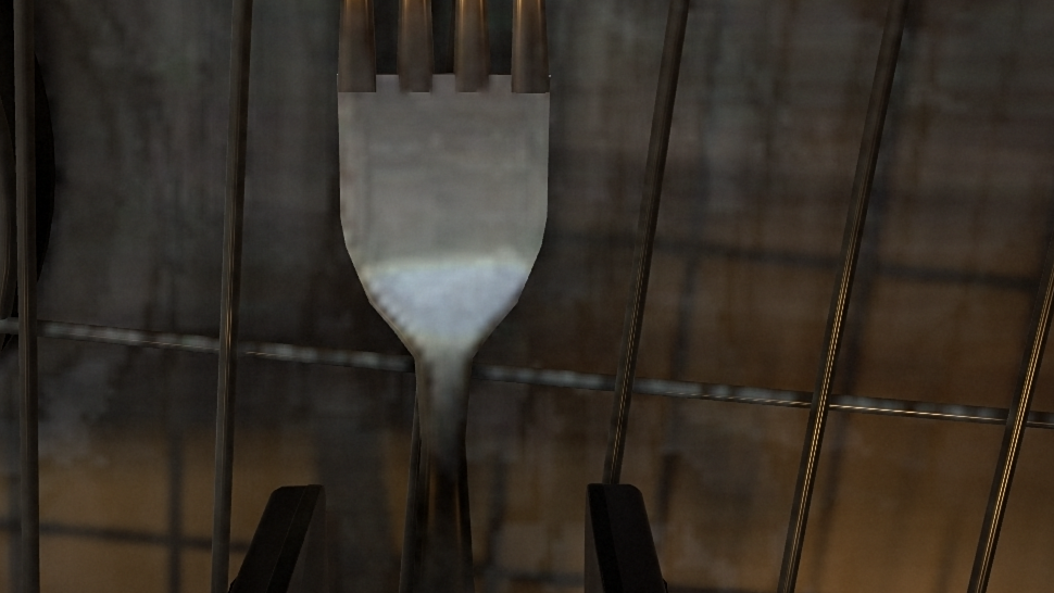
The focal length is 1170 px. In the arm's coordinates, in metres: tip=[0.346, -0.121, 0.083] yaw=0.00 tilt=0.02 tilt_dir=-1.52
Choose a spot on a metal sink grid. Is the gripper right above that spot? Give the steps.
Metal sink grid: at (26, 326)
Going straight down, the gripper lands at: (464, 414)
Gap right in the picture ≈ -0.057 m
Gap up in the picture ≈ 0.027 m
Picture right, in the arm's axes = (cos(yaw), sin(yaw)) = (cos(0.00), sin(0.00)) = (1.000, 0.000)
Picture up, in the arm's axes = (-sin(yaw), cos(yaw)) = (0.000, 1.000)
Move = gap right * picture right + gap up * picture up = -0.057 * (1.000, 0.000) + 0.027 * (0.000, 1.000) = (-0.057, 0.027) m
New position = tip + move = (0.346, -0.121) + (-0.057, 0.027) = (0.289, -0.094) m
Length of the move = sqrt((-0.057)^2 + 0.027^2) = 0.063 m
Lined up (within 0.02 m)? 0.063 >= 0.02, so no
